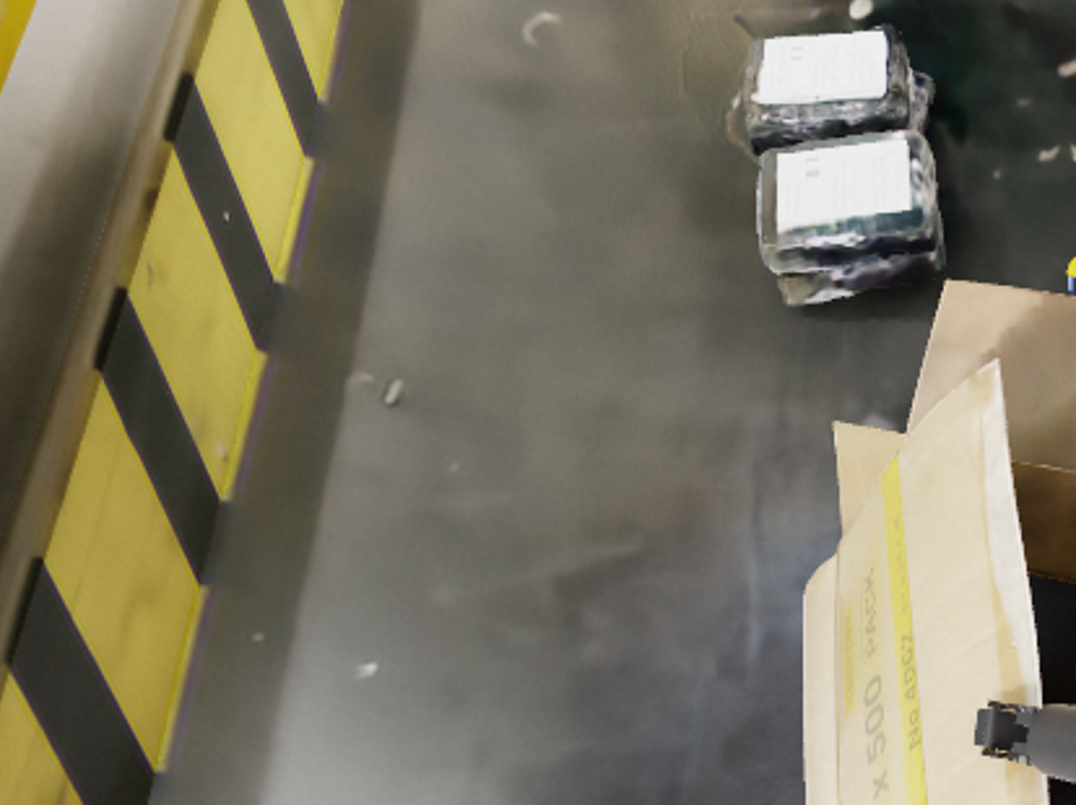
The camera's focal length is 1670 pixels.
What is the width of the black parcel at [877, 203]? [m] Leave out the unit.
0.19
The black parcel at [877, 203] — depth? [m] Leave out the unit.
1.76
